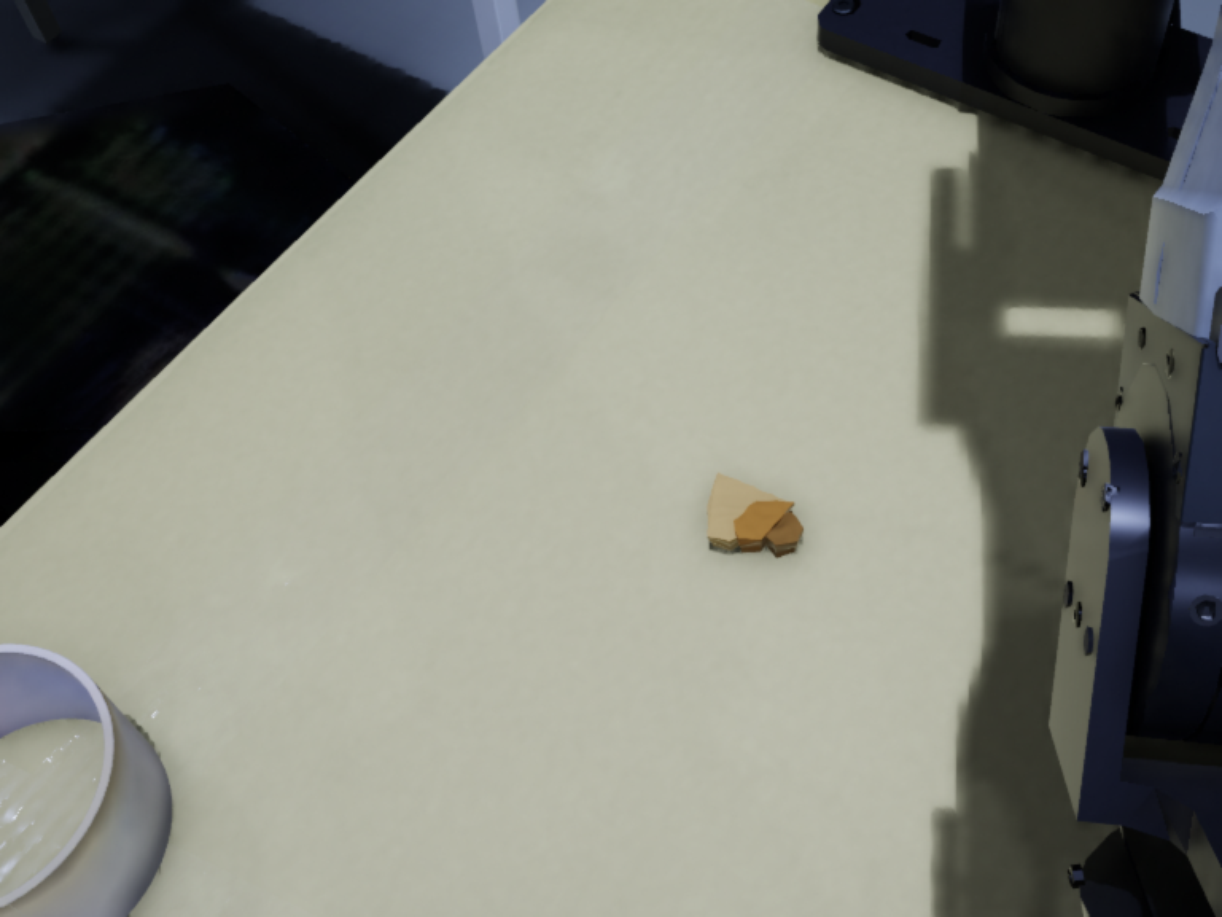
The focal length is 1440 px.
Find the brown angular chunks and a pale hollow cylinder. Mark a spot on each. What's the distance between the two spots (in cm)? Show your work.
Brown angular chunks: at (732, 518), depth ≈ 47.1 cm
Pale hollow cylinder: at (131, 799), depth ≈ 40.9 cm
Difference in the image plane ≈ 19.2 cm
Depth difference = 47.1 - 40.9 = 6.2 cm
Straight-line distance = √(difference in the image plane² + depth difference²) = √(19.2² + 6.2²) = 20.2 cm
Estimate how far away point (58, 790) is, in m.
0.448
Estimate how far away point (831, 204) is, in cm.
55.5
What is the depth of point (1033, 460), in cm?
48.2
